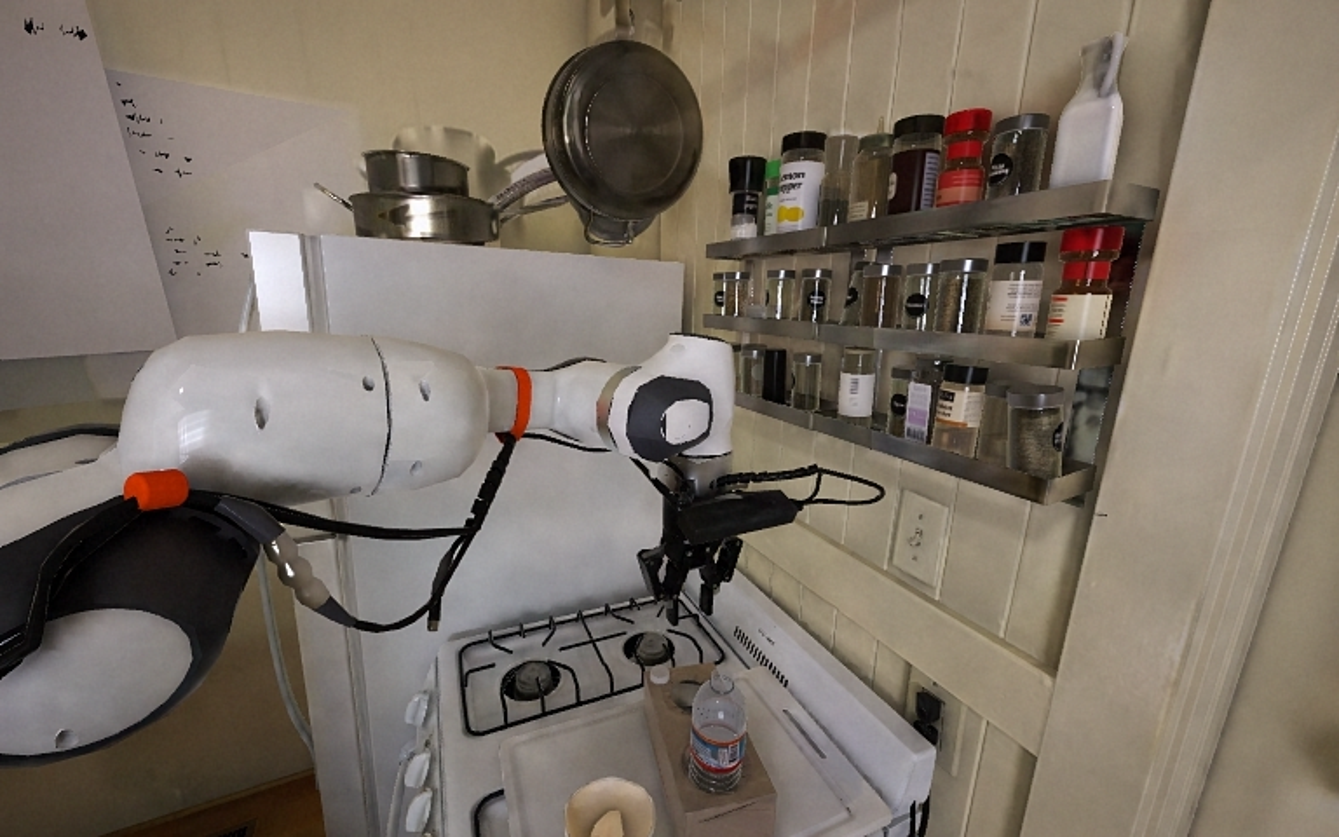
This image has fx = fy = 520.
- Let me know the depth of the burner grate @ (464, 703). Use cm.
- about 83.6 centimeters
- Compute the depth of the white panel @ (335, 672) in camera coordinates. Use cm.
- about 93.9 centimeters
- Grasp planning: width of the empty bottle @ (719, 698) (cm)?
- about 6.3 centimeters
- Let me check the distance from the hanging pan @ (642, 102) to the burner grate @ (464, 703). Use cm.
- about 96.8 centimeters
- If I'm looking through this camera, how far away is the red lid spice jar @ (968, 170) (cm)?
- about 53.0 centimeters
